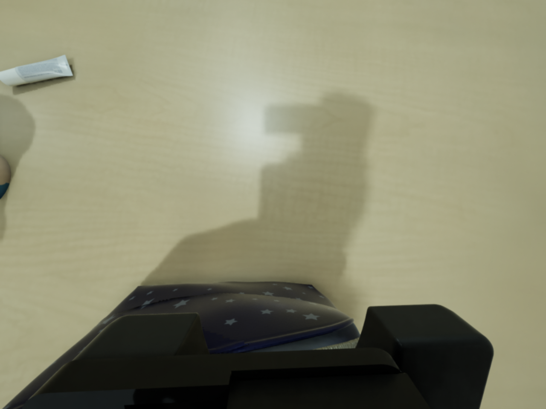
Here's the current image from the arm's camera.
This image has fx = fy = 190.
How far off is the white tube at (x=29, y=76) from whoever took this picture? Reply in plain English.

The white tube at (x=29, y=76) is at a depth of 214 millimetres.

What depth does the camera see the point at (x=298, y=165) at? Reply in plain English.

From where the picture was taken, the point at (x=298, y=165) is about 217 millimetres away.

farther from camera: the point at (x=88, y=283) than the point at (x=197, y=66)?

No

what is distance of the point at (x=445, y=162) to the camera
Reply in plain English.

From where the picture was taken, the point at (x=445, y=162) is about 222 millimetres away.

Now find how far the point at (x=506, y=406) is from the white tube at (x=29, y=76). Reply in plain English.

The segment joining the white tube at (x=29, y=76) and the point at (x=506, y=406) has a length of 599 millimetres.

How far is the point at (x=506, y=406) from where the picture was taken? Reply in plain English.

In camera coordinates, the point at (x=506, y=406) has a depth of 182 millimetres.

